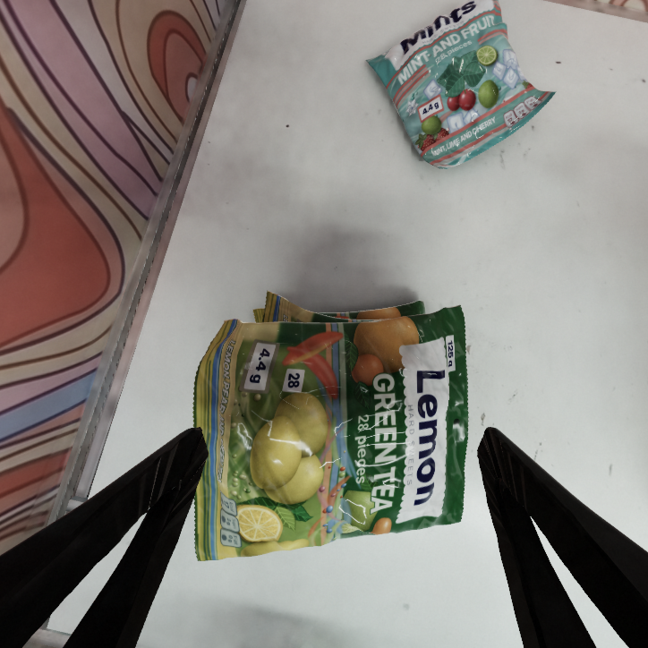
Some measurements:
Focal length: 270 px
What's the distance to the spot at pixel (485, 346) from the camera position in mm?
Close to 236 mm.
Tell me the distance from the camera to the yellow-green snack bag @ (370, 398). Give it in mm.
The camera is 138 mm from the yellow-green snack bag @ (370, 398).
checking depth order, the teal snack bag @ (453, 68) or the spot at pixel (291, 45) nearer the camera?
The teal snack bag @ (453, 68), by the look of it.
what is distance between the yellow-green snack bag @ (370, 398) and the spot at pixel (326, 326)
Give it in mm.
That's roughly 44 mm.
